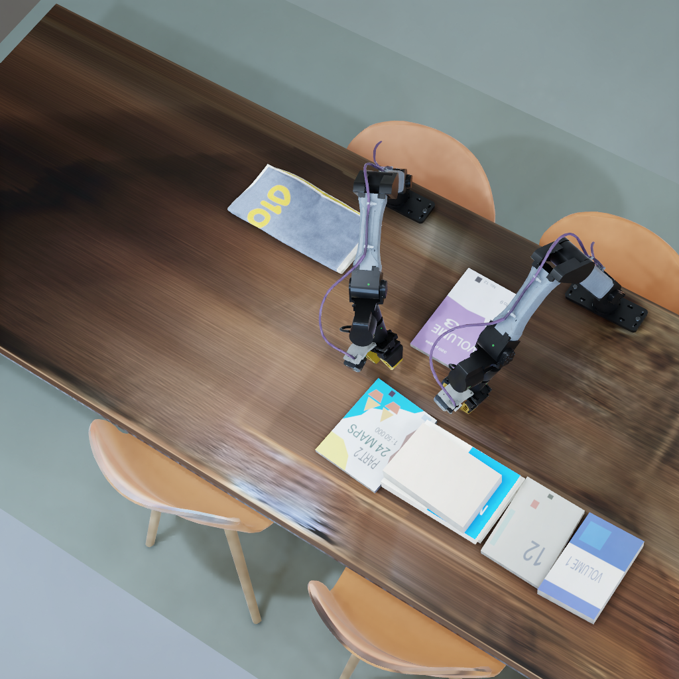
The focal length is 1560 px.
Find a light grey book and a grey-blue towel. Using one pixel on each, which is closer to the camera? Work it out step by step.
Light grey book: pixel (542, 514), depth ~ 358.0 cm
Grey-blue towel: pixel (267, 200), depth ~ 408.8 cm
Comparison: 358.0 < 408.8
Closer: light grey book
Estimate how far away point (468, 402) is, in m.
3.66
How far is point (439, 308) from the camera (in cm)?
387.9
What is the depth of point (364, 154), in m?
4.23
